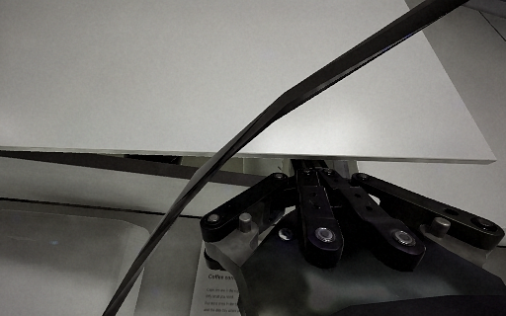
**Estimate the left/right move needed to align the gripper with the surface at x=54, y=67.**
226 mm left

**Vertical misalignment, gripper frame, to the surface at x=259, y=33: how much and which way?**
100 mm up

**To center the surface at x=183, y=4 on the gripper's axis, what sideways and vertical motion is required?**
126 mm left; 135 mm up

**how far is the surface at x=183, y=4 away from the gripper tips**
219 mm

